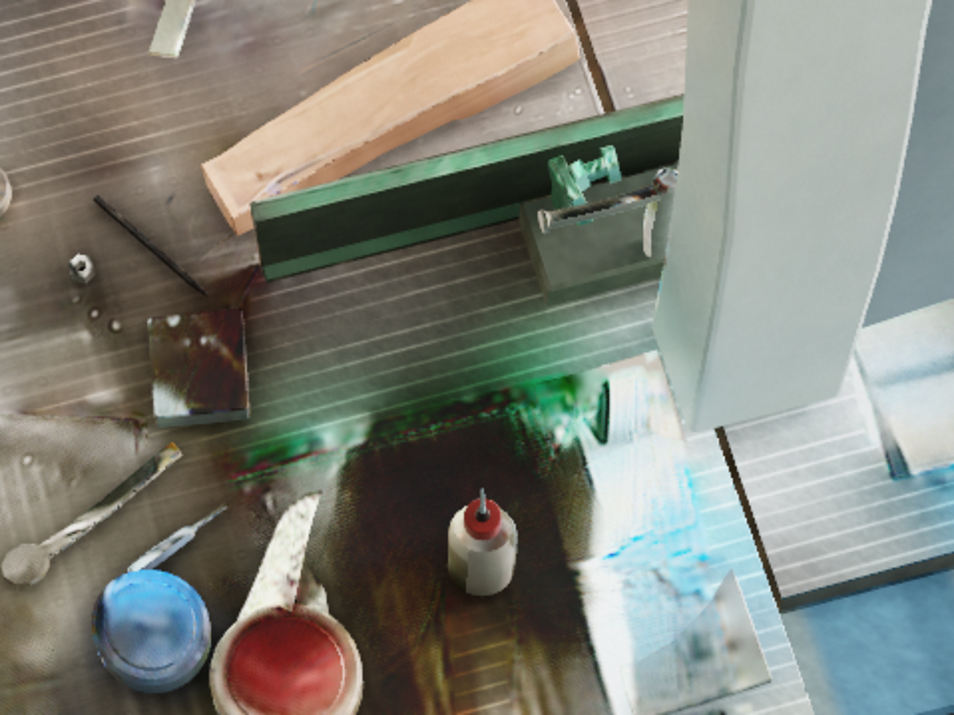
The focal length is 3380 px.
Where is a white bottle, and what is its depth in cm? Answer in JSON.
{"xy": [498, 556], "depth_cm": 208.9}
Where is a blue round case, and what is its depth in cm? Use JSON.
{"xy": [128, 620], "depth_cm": 212.9}
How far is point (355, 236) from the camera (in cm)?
223.1
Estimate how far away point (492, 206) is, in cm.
224.4
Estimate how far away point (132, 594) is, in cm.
213.7
